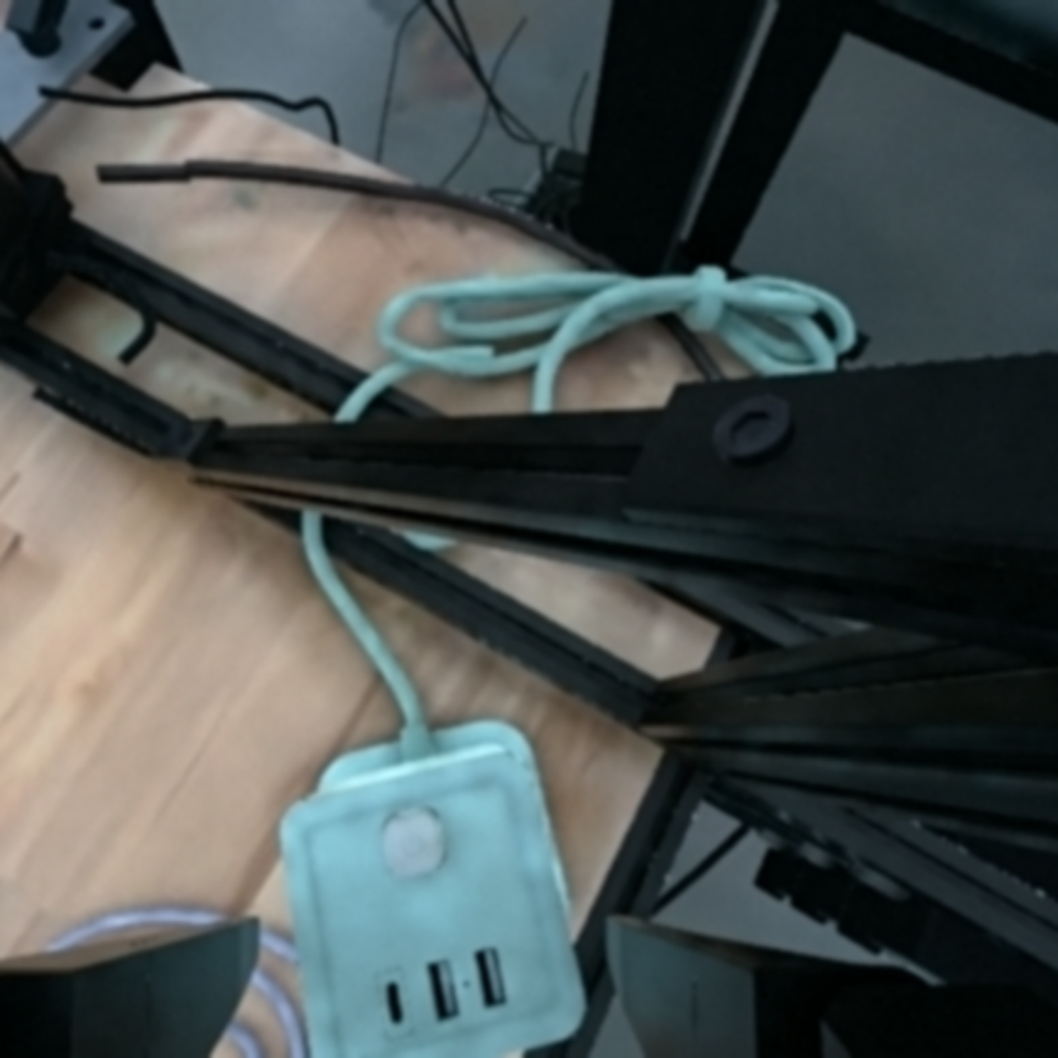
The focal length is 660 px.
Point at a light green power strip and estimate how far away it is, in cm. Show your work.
Location: (481, 914)
Edges: (291, 915), (562, 876)
Size in pixels = √((562 - 291)² + (915 - 876)²) = 274 px
True size ≈ 6.7 cm
Distance = focal length × true size / size in pixels = 660 × 6.7 / 274 = 16.1 cm
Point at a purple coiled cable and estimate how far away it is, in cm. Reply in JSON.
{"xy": [104, 922], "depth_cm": 23.7}
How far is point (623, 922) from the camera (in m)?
0.152
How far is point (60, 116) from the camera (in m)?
0.350
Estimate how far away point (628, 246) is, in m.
0.558
